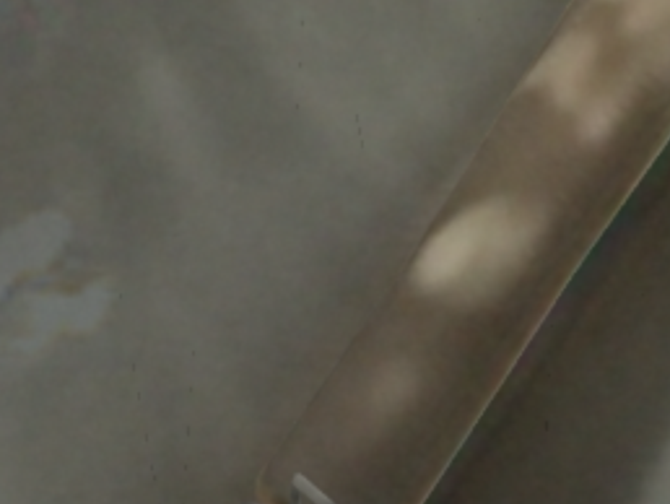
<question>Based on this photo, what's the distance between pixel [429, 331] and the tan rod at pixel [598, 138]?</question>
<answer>Close to 28 mm.</answer>
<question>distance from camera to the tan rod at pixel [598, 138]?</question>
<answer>464 mm, roughly.</answer>
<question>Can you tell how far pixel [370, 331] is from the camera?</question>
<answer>Maybe 465 mm.</answer>
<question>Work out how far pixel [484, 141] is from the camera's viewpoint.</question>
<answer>About 469 mm from the camera.</answer>
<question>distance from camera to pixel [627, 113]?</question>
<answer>Close to 465 mm.</answer>
